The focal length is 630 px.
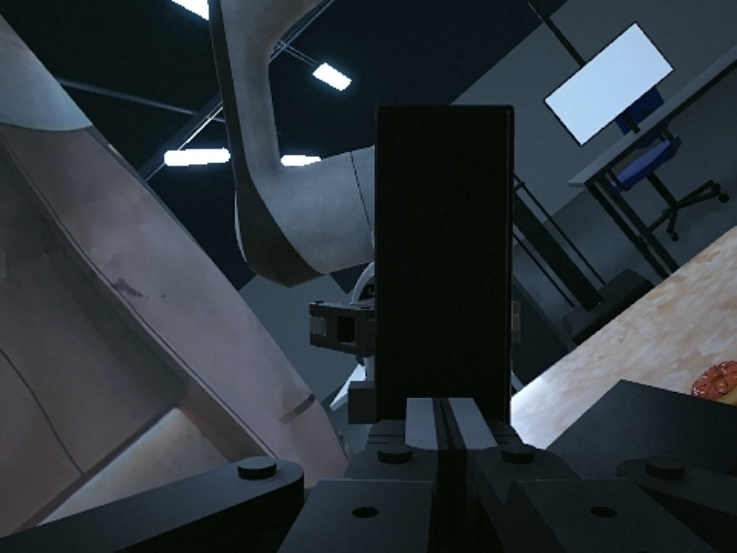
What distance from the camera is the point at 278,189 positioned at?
20.28 inches

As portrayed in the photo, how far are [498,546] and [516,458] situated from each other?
0.038 feet

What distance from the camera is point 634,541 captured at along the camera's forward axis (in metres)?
0.052

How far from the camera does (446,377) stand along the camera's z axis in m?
0.133

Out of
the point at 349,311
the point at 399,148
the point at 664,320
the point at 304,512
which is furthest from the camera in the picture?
the point at 664,320

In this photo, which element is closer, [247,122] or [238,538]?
[238,538]

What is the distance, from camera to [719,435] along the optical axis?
10.58 inches

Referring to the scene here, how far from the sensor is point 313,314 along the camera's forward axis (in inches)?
14.52

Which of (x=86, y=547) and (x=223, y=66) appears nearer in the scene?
(x=86, y=547)

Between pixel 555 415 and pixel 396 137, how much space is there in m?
0.766

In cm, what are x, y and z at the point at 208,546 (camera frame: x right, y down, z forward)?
(-1.8, 3.0, 7.1)

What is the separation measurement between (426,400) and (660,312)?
2.732ft

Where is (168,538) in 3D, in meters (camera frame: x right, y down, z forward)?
(-0.021, 0.027, 0.067)

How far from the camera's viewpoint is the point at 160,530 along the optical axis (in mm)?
67

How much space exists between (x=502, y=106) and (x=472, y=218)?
0.024 meters

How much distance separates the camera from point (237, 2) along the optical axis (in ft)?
1.539

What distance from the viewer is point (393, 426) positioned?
0.123 metres

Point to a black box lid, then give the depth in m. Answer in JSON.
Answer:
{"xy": [456, 231], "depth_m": 0.131}
